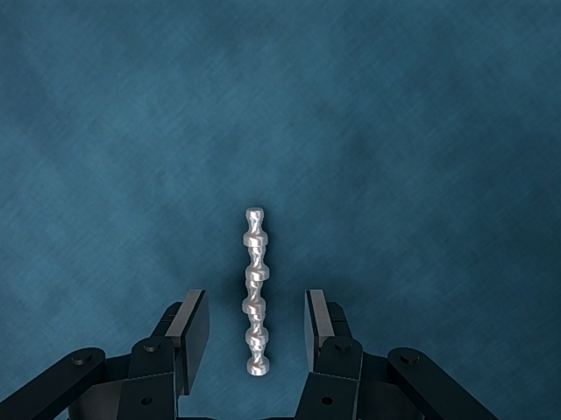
1. which closer to fingertip, the surface at (339, 45) or the white knobbly rod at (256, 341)
white knobbly rod
2. whats the distance to the surface at (529, 137) from the gripper fingers
(Unit: cm) Number only.
13.7
3. Tell me the distance from the viewpoint to the surface at (185, 213). (Unit: cm) Number only.
17.8
4. From the wrist camera, does the surface at (185, 213) show up left or right of the gripper?
left
